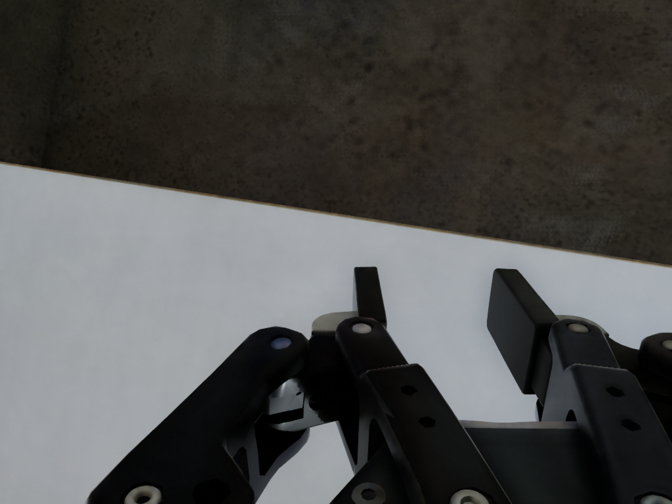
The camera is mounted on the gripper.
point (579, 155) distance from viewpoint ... 57.5 cm
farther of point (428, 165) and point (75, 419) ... Point (428, 165)
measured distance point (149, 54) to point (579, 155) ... 53.5 cm
